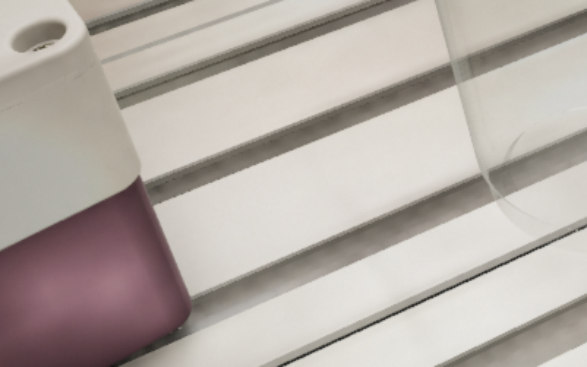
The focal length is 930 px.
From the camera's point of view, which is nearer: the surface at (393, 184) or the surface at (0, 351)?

the surface at (0, 351)

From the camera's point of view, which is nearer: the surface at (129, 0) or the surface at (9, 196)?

the surface at (9, 196)

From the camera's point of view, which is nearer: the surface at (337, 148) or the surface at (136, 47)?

the surface at (337, 148)

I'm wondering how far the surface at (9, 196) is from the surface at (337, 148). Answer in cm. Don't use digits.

nine centimetres

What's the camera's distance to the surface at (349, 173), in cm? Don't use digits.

twenty-one centimetres

